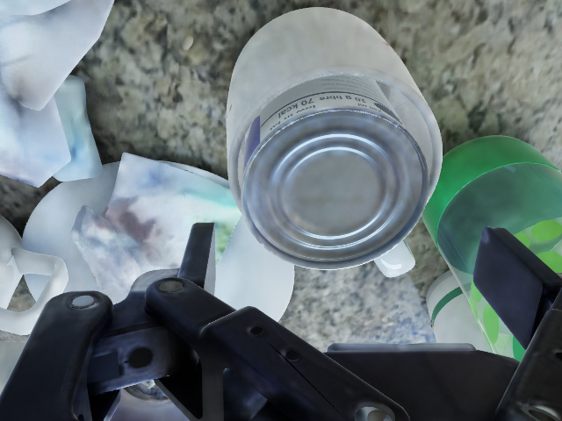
finger alignment to pixel (12, 285): 7.6 inches to the left; 3.7 inches down
pixel (111, 107) left or right of hand: left
pixel (219, 215) L/R of the gripper: left
remaining gripper advance to pixel (111, 107): 5.6 inches
pixel (219, 215) forward distance from tips along the gripper's pointing direction: 5.5 inches
pixel (111, 107) vertical misalignment, end effector frame: 0.7 inches up
